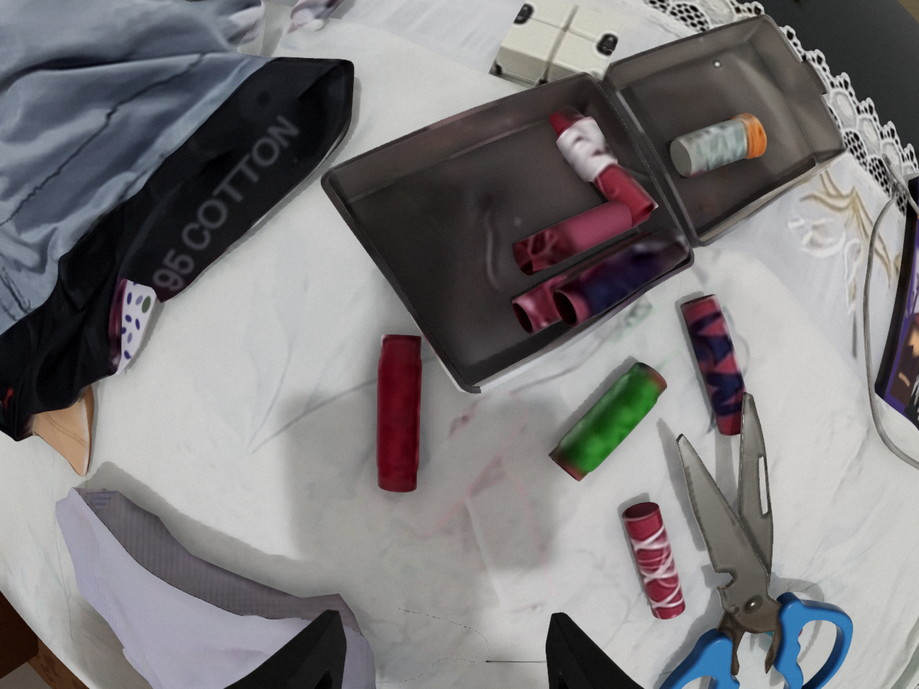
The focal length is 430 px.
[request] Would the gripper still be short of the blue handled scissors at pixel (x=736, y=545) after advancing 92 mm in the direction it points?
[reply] no
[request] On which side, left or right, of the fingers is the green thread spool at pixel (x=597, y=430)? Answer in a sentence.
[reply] Relative to the end effector, the green thread spool at pixel (x=597, y=430) falls on the right.
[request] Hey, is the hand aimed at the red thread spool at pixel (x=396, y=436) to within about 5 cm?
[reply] yes
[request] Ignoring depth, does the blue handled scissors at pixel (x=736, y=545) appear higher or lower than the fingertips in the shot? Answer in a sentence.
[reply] The blue handled scissors at pixel (x=736, y=545) is higher in the shot.
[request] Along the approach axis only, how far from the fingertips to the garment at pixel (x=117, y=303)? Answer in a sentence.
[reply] The forward offset of the garment at pixel (x=117, y=303) from the gripper's fingertips along the gripper's axis is 8 cm.
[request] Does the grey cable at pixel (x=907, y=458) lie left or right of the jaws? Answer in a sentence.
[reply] To line up with the grey cable at pixel (x=907, y=458), the gripper must shift right.
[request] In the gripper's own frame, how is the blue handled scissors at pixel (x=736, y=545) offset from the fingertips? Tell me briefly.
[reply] It's 12 cm right, 3 cm down and 5 cm forward.
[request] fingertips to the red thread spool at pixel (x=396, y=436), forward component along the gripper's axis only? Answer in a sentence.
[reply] For the fingertips to be even with the red thread spool at pixel (x=396, y=436), the arm must advance 7 cm.
